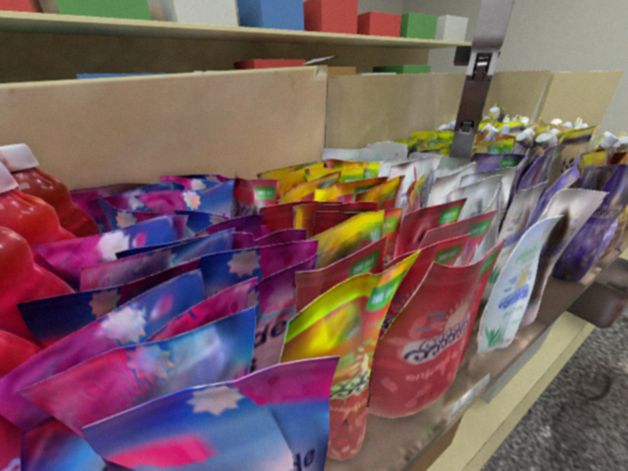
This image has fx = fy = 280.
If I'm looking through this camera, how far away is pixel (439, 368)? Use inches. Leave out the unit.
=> 9.8
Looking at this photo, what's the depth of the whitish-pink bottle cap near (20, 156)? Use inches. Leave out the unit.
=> 11.7
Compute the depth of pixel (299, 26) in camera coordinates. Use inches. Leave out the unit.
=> 66.4
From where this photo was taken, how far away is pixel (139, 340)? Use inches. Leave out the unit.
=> 7.9
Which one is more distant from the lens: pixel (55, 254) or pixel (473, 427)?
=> pixel (473, 427)
